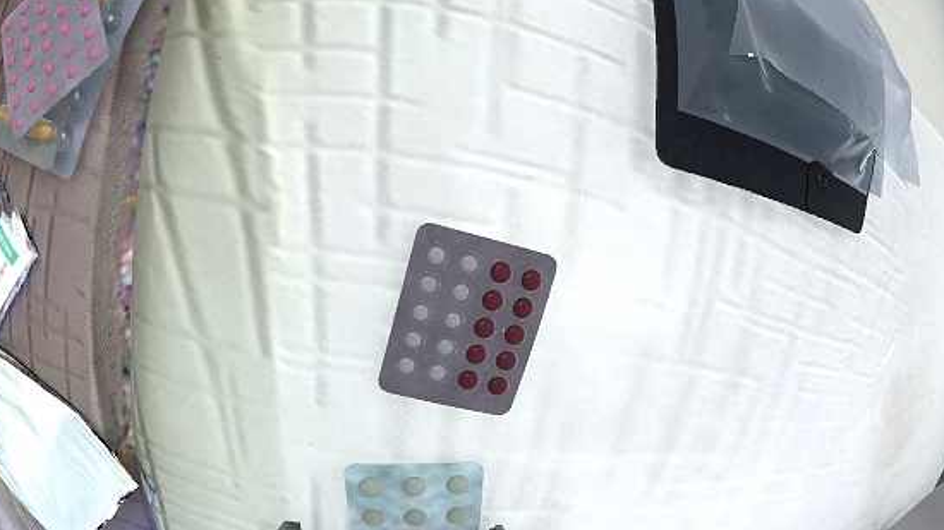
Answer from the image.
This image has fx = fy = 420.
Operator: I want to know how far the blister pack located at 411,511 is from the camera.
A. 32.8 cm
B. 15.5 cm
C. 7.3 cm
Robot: B.
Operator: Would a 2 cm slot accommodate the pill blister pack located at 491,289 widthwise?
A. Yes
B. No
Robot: B.
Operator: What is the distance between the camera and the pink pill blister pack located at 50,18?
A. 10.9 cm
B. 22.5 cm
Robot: A.
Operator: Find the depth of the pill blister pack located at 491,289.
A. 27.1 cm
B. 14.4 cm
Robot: B.
